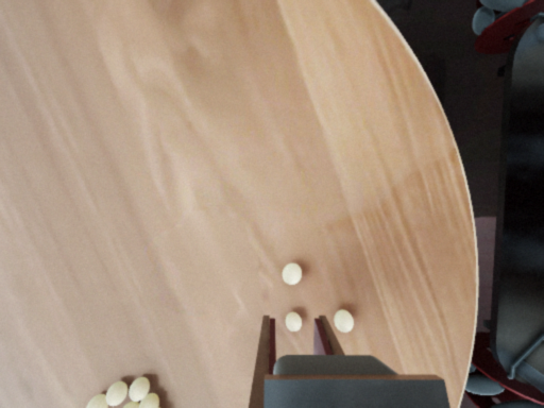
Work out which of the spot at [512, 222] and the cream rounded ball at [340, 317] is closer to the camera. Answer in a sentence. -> Looking at the spot at [512, 222] and the cream rounded ball at [340, 317], the camera sits closer to the cream rounded ball at [340, 317].
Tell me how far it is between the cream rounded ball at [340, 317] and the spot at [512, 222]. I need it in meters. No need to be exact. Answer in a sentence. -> The estimated distance from the spot at [512, 222] to the cream rounded ball at [340, 317] is 0.34 m.
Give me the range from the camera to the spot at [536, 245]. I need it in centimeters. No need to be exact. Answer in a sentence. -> Along the camera's viewing axis, the spot at [536, 245] is 31 cm out.
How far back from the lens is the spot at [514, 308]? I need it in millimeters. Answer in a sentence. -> The spot at [514, 308] has a depth from the camera of 323 mm.
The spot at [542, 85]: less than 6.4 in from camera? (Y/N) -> N.
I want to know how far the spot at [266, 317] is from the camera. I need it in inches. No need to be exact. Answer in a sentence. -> From where the picture was taken, the spot at [266, 317] is about 5 in away.
